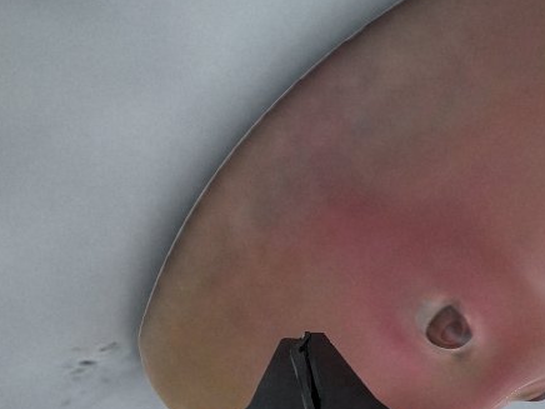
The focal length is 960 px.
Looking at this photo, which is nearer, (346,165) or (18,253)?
(346,165)

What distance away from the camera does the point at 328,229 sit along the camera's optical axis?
0.669 ft

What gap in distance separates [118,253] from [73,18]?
7.7 cm

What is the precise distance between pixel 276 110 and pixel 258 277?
3.7 centimetres

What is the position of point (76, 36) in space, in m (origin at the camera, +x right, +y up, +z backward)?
(-0.038, 0.032, -0.185)

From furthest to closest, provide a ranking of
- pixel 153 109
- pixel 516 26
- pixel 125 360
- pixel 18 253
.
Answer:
pixel 125 360, pixel 18 253, pixel 153 109, pixel 516 26

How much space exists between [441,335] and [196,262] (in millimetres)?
61

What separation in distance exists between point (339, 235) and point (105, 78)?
5.8 centimetres

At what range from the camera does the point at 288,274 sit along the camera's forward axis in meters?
0.212

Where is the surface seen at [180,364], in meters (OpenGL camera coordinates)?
(-0.024, -0.041, -0.249)

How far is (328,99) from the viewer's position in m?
0.202

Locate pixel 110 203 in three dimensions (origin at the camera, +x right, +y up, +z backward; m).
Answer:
(-0.038, 0.000, -0.226)

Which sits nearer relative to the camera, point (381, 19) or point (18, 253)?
point (381, 19)

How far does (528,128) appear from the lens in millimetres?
186

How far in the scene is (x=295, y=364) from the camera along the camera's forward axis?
144mm

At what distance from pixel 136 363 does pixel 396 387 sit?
92 mm

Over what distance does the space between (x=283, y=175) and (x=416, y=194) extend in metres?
0.031

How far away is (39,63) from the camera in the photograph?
0.614ft

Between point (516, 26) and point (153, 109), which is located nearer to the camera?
point (516, 26)

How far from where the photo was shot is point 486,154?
0.189 metres

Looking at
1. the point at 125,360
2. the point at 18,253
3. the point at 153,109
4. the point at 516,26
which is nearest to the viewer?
the point at 516,26

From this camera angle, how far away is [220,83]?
0.672ft

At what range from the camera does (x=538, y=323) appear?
0.684 ft
